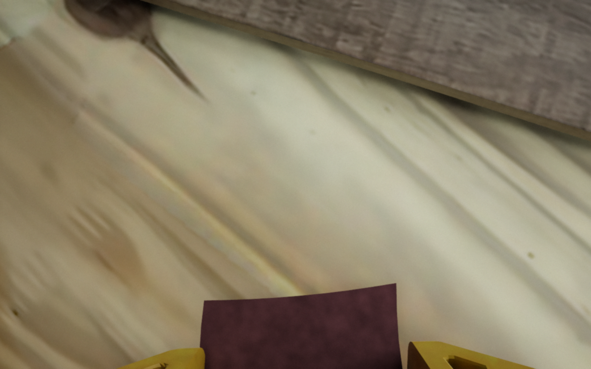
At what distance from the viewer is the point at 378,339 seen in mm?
94

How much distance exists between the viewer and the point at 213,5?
0.16m

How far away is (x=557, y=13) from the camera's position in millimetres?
155

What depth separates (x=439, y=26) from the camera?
15.6cm

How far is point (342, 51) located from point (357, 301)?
0.09m

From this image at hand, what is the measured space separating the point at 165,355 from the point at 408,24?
0.400 feet

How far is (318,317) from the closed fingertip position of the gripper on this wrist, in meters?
0.009

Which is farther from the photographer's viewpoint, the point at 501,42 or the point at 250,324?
the point at 501,42

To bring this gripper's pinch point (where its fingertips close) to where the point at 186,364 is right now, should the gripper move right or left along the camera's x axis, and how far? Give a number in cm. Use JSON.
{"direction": "left", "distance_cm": 2.0}

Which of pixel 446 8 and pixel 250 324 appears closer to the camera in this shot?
pixel 250 324

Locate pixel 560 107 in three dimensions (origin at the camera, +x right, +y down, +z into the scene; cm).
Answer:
(7.9, -2.3, 14.7)

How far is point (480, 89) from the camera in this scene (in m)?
0.15

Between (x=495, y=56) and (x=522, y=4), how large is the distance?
2.1 cm

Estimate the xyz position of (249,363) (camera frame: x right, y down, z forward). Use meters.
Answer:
(-0.009, 0.034, 0.092)

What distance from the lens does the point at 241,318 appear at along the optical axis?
9.5cm

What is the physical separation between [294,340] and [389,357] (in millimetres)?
18

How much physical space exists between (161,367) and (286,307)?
25mm

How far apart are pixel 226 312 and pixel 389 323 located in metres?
0.03

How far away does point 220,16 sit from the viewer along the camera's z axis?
0.524 feet

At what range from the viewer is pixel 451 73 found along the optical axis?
0.15m

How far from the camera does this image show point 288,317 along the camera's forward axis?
0.311 feet

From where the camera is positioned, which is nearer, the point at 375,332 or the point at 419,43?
the point at 375,332

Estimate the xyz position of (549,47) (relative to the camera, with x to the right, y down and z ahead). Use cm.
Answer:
(7.9, -4.2, 15.2)

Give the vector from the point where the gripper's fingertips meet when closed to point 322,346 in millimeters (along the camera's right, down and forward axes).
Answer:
(3, -4, 0)
